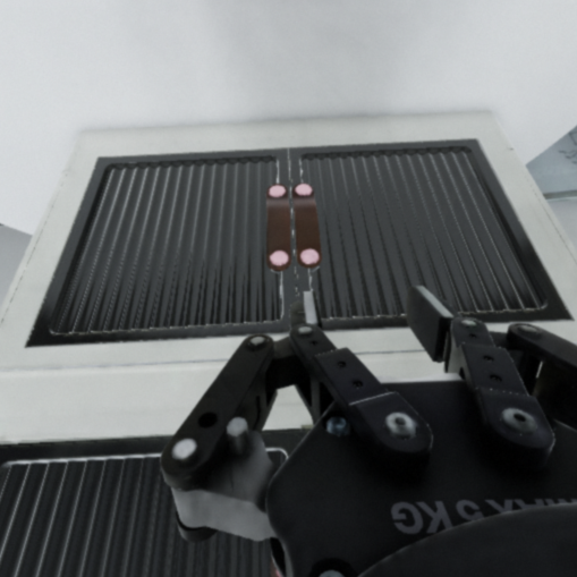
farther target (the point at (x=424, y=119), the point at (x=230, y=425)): The point at (x=424, y=119).
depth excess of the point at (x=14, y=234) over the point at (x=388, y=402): 24.2 inches.
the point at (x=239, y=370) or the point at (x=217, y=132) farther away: The point at (x=217, y=132).
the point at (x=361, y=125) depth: 13.3 inches.
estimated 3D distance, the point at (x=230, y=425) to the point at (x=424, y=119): 14.8 inches.
